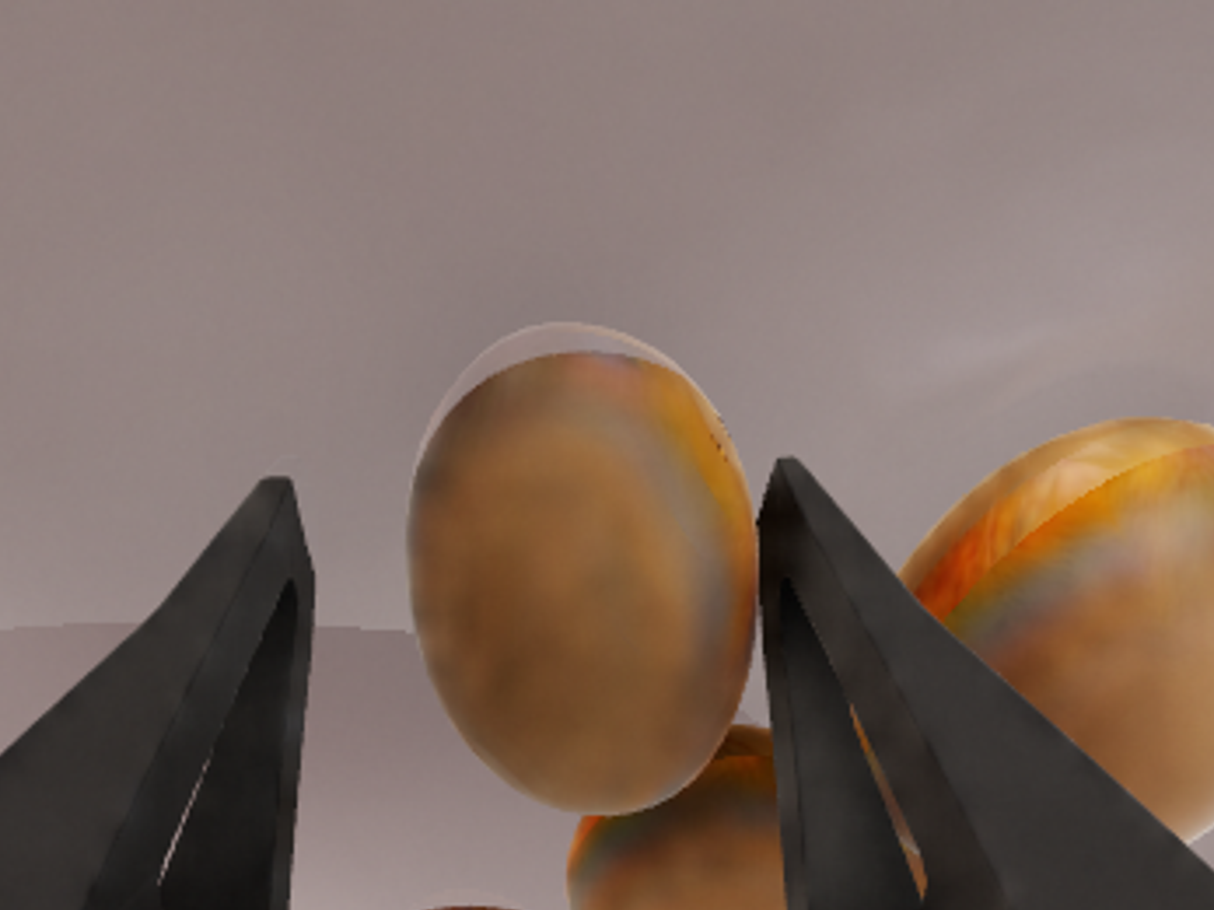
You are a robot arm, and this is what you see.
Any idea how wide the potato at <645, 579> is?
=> 4.1cm
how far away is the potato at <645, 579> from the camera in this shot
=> 9.7cm
